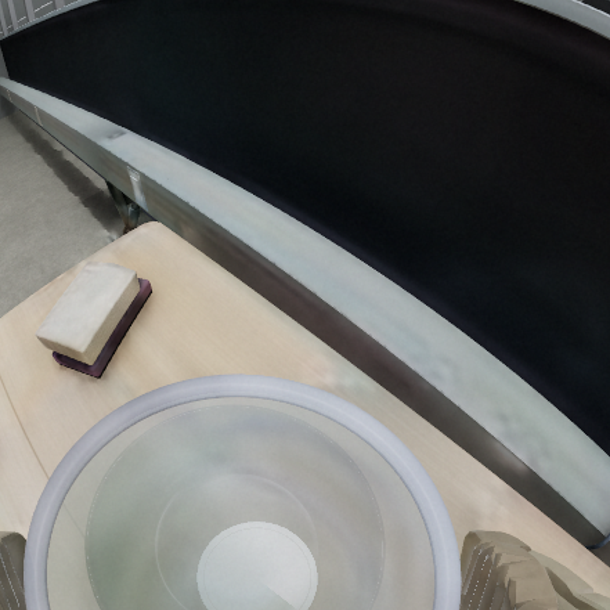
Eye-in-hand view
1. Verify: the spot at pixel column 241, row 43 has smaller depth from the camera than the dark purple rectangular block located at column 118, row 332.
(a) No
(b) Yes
a
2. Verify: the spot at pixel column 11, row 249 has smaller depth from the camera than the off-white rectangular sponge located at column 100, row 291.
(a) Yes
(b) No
b
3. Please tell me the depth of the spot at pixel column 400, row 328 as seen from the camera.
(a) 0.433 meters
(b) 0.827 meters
a
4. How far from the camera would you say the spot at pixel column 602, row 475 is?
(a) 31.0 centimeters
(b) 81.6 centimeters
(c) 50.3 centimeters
a
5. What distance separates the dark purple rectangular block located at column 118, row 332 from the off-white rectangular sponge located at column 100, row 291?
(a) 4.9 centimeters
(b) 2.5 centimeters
a
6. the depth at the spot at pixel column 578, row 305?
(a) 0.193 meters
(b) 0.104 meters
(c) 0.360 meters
c
